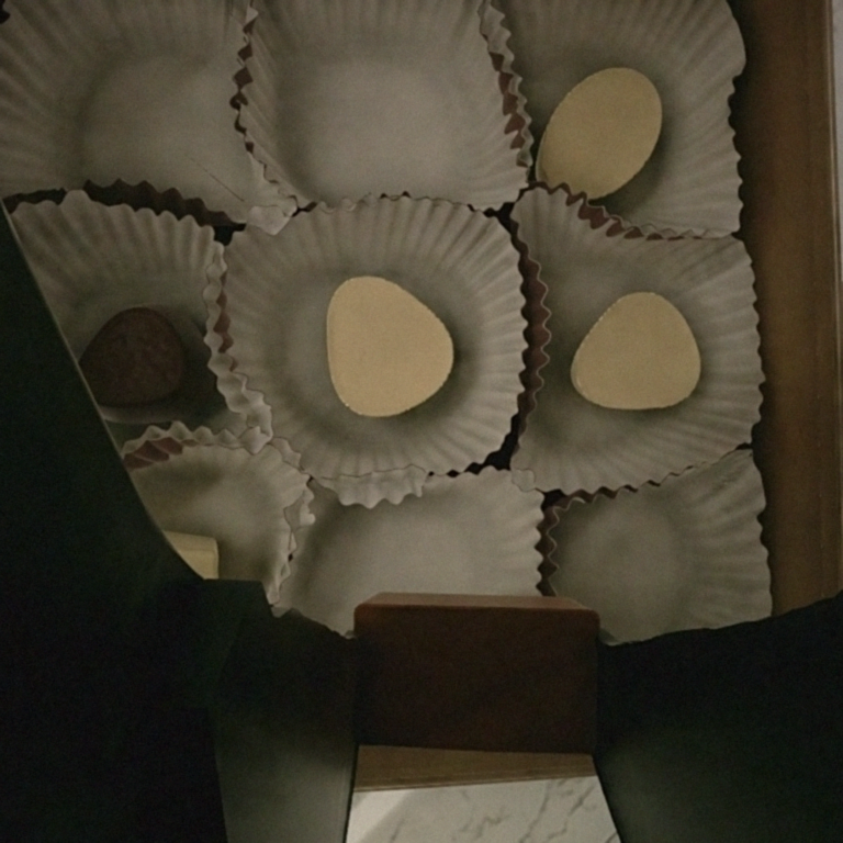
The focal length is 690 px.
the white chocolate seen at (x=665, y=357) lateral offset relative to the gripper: 5.6 cm to the right.
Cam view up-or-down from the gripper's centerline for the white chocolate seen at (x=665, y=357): Up.
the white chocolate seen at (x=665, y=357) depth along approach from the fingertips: 8.7 cm.
